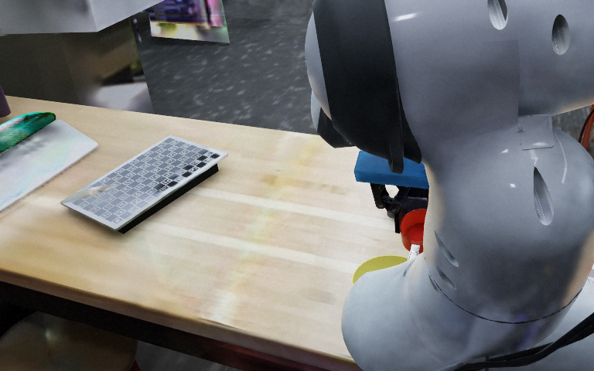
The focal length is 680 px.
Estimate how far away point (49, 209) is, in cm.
141.8
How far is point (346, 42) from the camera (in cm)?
35.6
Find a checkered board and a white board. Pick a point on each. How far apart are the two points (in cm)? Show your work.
Checkered board: pixel (127, 192), depth ≈ 138.7 cm
White board: pixel (20, 163), depth ≈ 157.4 cm
Difference in the image plane ≈ 30.2 cm
Depth difference = 157.4 − 138.7 = 18.7 cm
Total distance = √(difference in the image plane² + depth difference²) = √(30.2² + 18.7²) = 35.5 cm
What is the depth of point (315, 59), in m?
0.377
